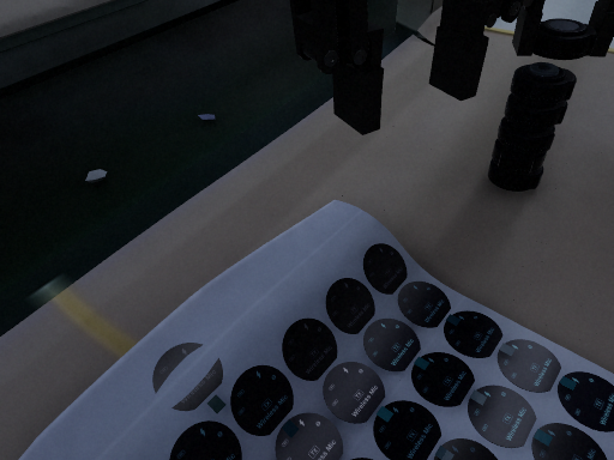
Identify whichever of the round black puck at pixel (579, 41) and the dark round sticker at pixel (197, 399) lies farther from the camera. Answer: The round black puck.
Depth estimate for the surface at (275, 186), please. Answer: 0.301m.
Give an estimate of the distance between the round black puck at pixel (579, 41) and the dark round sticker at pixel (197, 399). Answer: 0.238m.
